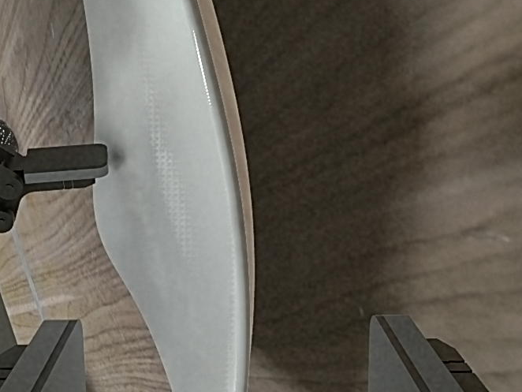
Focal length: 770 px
[INFO] fingertip move to point [36, 61]: left by 11 centimetres, up by 5 centimetres, forward by 34 centimetres
[INFO] the white plate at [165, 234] left-right relation to gripper: left
[INFO] camera depth of the white plate: 33 centimetres
